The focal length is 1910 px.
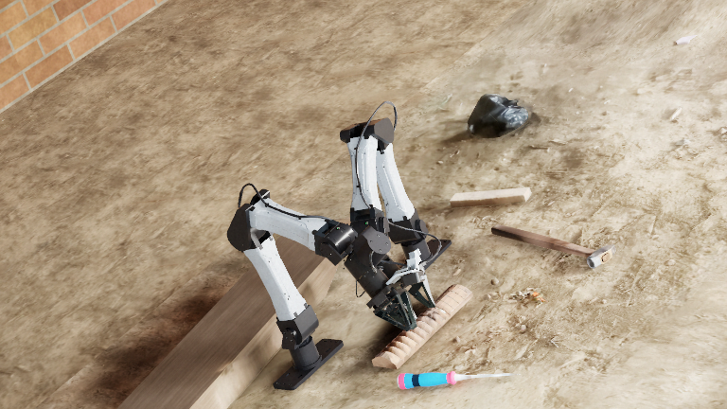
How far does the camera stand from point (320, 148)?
18.721 feet

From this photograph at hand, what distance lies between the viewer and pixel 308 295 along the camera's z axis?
4.74 meters

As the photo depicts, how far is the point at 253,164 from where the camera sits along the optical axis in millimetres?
5767

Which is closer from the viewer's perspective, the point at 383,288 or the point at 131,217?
the point at 383,288

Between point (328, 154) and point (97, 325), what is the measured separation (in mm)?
935

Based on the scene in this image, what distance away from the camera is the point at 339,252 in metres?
4.18

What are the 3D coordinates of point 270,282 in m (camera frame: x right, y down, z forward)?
(-0.214, 0.179, 4.385)

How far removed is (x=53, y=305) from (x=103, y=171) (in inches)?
35.47

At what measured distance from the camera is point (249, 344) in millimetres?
4533

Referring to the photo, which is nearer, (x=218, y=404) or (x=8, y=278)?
(x=218, y=404)

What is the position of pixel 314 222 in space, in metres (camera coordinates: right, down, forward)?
(-0.108, 0.041, 4.224)

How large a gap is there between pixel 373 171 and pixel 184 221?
1.15 m

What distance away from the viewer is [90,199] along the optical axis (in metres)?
5.95

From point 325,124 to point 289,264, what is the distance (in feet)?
3.57

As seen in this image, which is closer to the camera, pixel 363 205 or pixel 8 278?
pixel 363 205

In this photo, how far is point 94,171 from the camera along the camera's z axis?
6.16 meters

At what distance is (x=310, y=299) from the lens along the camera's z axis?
4.75m
